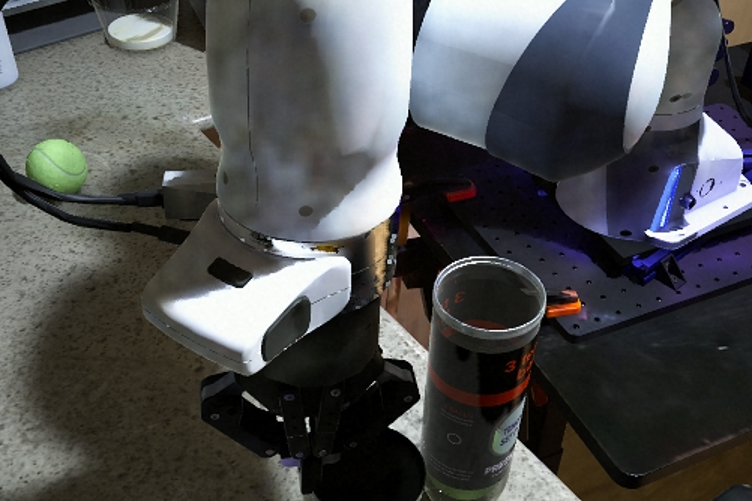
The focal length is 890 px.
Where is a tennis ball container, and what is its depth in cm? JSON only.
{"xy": [475, 471], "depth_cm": 66.5}
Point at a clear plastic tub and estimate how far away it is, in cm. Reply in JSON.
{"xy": [135, 17], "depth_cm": 123.6}
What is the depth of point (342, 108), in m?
0.35
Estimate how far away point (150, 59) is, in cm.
127.3
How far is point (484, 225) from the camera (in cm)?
100.1
